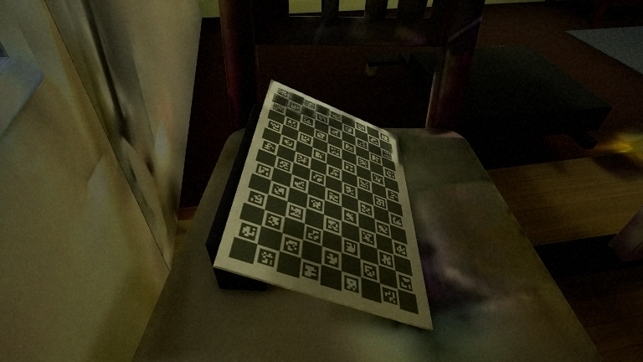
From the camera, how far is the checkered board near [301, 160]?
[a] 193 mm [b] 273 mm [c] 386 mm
[c] 386 mm
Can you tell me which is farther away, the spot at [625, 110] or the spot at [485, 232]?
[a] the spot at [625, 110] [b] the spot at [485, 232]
[a] the spot at [625, 110]
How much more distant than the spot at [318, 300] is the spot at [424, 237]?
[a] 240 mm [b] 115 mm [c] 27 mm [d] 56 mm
[d] 56 mm
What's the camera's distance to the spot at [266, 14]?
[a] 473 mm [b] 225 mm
[a] 473 mm
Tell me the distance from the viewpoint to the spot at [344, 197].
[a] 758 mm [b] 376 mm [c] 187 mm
[b] 376 mm
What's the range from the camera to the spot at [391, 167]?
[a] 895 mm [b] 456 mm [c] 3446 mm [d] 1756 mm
[b] 456 mm
